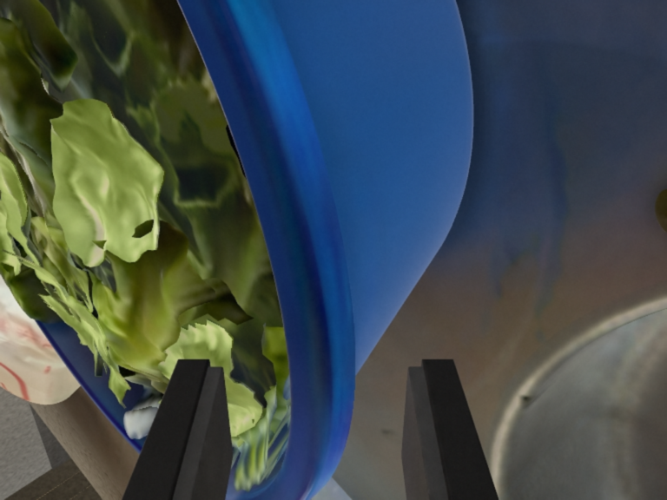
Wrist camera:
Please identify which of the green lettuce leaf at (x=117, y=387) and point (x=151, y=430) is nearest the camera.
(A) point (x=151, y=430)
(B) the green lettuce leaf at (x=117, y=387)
A
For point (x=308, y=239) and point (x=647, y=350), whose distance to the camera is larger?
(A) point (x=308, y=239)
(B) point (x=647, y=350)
B
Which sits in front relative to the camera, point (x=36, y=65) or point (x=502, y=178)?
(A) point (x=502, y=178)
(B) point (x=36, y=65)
B
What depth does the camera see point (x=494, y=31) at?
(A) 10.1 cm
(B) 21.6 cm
B
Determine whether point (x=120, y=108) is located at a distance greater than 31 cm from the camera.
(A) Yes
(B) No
B
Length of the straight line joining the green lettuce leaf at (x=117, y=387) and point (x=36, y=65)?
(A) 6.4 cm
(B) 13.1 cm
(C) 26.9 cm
B
